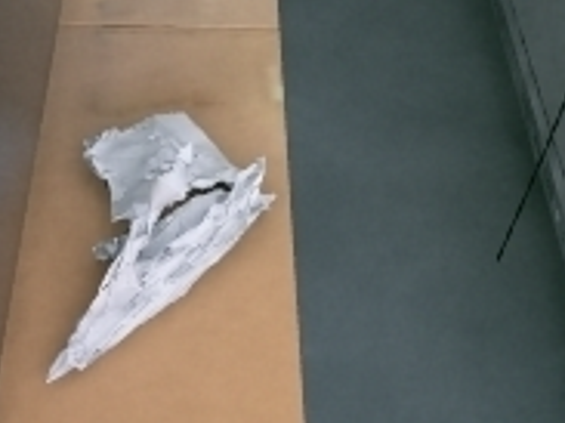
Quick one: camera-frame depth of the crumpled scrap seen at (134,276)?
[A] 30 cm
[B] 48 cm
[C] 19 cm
B
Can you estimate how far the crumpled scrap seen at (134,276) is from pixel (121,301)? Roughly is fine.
1 cm.
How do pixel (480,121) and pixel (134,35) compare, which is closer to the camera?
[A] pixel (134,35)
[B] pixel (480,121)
A
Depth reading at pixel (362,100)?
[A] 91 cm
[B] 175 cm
B
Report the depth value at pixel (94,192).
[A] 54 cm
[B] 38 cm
A
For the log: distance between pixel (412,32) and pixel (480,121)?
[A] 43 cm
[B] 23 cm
B
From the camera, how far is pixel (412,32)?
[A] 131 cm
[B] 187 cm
B
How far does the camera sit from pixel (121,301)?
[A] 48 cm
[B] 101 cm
A
